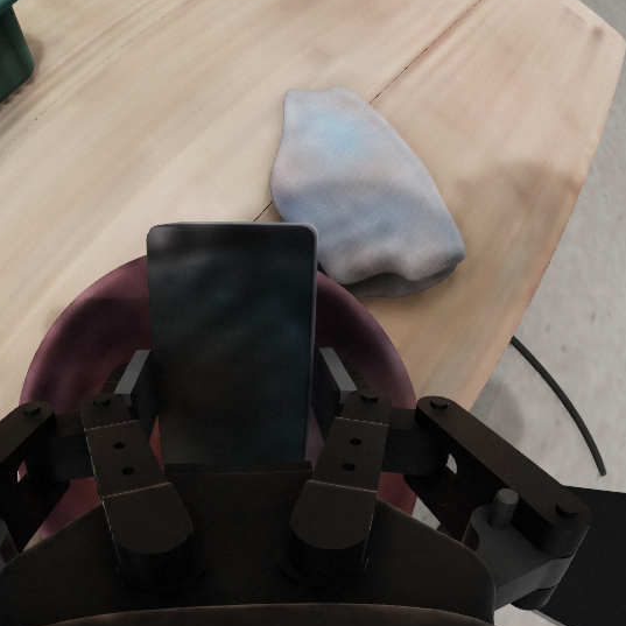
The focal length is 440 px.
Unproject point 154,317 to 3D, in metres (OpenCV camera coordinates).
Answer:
(-0.050, 0.001, 0.135)

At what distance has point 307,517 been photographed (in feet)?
0.202

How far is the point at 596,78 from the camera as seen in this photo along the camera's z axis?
310 millimetres

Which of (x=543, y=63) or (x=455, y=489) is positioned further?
(x=543, y=63)

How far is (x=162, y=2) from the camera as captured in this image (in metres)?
0.257

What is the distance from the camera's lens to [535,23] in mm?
315

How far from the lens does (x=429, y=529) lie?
7.1 cm

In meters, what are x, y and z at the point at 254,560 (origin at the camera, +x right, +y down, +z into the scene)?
(-0.008, 0.039, 0.062)

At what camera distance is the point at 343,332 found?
0.552ft

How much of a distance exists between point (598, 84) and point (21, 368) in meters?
0.482

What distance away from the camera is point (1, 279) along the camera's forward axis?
0.637ft

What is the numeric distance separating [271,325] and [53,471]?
75 mm

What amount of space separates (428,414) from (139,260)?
111 millimetres

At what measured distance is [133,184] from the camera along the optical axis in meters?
0.218

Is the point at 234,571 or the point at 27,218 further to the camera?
the point at 27,218

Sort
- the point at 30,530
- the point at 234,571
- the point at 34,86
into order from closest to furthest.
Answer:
the point at 234,571
the point at 30,530
the point at 34,86

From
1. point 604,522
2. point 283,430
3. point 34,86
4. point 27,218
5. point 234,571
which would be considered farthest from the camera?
point 604,522

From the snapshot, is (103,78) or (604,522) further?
(604,522)

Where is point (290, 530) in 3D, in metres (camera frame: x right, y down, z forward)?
(-0.003, 0.032, 0.060)

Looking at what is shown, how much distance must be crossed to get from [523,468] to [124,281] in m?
0.140

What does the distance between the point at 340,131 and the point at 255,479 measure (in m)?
0.193

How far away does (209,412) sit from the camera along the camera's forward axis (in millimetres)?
141

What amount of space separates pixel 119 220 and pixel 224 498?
0.590 feet
